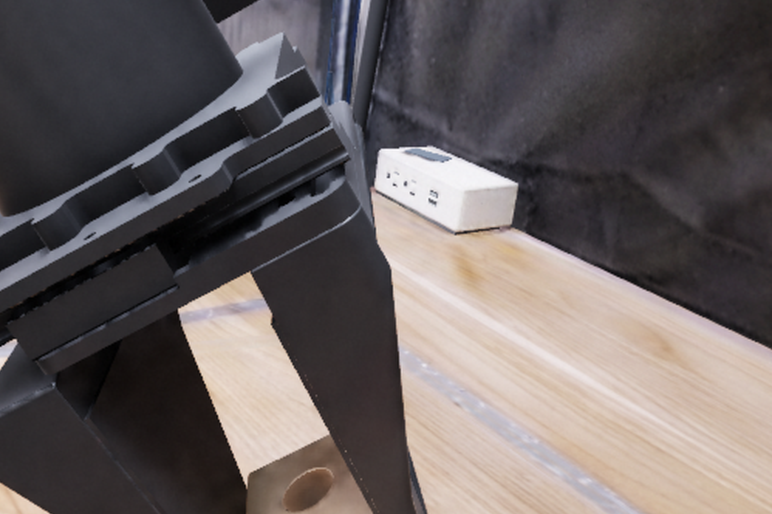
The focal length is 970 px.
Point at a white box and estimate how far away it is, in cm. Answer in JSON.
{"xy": [471, 209], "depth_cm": 90.8}
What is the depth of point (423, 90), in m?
1.110
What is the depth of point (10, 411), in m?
0.162
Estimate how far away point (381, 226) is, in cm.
91.8
